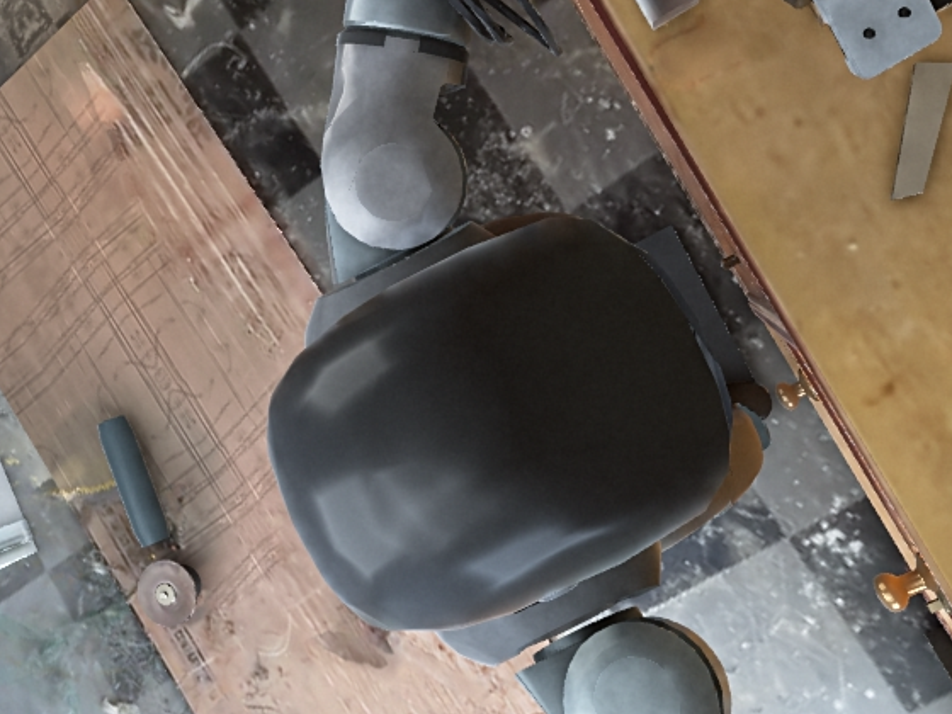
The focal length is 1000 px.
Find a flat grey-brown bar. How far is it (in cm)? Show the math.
Pixel: (918, 158)
Opposite edges: (909, 195), (935, 63)
Apparent size = √((935 - 909)² + (195 - 63)²) = 135 px
True size ≈ 8.7 cm
Distance = focal length · true size / apparent size = 1000 · 8.7 / 135 = 64.4 cm
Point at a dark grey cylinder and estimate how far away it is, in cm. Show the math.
Pixel: (145, 493)
Opposite edges: (109, 418), (156, 542)
Apparent size = √((156 - 109)² + (542 - 418)²) = 133 px
True size ≈ 22.5 cm
Distance = focal length · true size / apparent size = 1000 · 22.5 / 133 = 169.2 cm
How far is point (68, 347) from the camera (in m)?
1.796
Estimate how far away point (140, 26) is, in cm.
173.8
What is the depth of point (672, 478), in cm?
28.4
